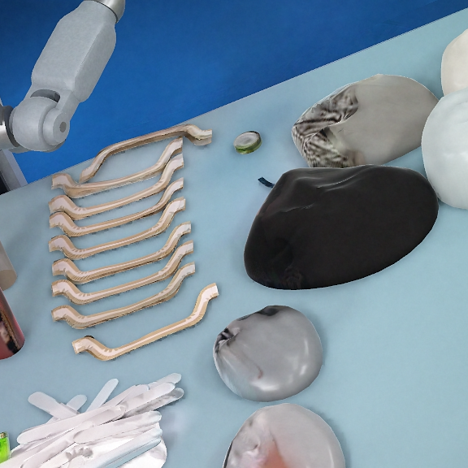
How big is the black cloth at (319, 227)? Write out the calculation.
Actual size ~ 33.0 cm
Edges: (249, 231), (434, 222)
Size in the image = sqrt((434 - 249)**2 + (231 - 222)**2) = 185 px
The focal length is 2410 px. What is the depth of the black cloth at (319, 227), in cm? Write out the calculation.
Distance = focal length * actual size / size in the image = 2410 * 33.0 / 185 = 429.9 cm
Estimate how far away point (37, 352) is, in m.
4.26
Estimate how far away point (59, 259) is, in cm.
444.2
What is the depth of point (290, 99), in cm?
459.6
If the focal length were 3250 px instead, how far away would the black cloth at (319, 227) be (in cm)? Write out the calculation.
Distance = focal length * actual size / size in the image = 3250 * 33.0 / 185 = 579.7 cm
